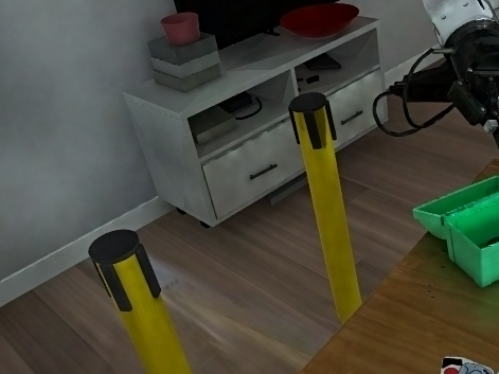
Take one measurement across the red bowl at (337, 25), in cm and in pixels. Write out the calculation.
Real size ≈ 31.2 cm
Edges: (281, 25), (355, 17)
Apparent size = √((355 − 281)² + (25 − 17)²) = 74 px
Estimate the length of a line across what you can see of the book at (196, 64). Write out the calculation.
Real size ≈ 25.2 cm
Edges: (154, 68), (219, 62)
Apparent size = √((219 − 154)² + (68 − 62)²) = 65 px
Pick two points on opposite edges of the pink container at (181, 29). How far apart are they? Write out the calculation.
Real size ≈ 12.4 cm
Edges: (164, 30), (199, 26)
Apparent size = √((199 − 164)² + (30 − 26)²) = 35 px
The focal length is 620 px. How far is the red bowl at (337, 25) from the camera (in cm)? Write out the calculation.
Distance = focal length × real size ÷ apparent size = 620 × 31.2 ÷ 74 = 261.4 cm
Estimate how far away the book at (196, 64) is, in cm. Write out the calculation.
Distance = focal length × real size ÷ apparent size = 620 × 25.2 ÷ 65 = 240.4 cm
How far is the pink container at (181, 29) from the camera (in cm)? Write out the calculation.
Distance = focal length × real size ÷ apparent size = 620 × 12.4 ÷ 35 = 219.7 cm
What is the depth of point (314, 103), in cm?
113.2
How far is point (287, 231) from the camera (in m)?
2.51
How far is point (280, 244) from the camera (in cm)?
244.5
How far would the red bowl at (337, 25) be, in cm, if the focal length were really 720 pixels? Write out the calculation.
Distance = focal length × real size ÷ apparent size = 720 × 31.2 ÷ 74 = 303.6 cm
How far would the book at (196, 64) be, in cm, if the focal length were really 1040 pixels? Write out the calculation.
Distance = focal length × real size ÷ apparent size = 1040 × 25.2 ÷ 65 = 403.2 cm
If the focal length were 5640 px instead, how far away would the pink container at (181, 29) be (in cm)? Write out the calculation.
Distance = focal length × real size ÷ apparent size = 5640 × 12.4 ÷ 35 = 1998.2 cm
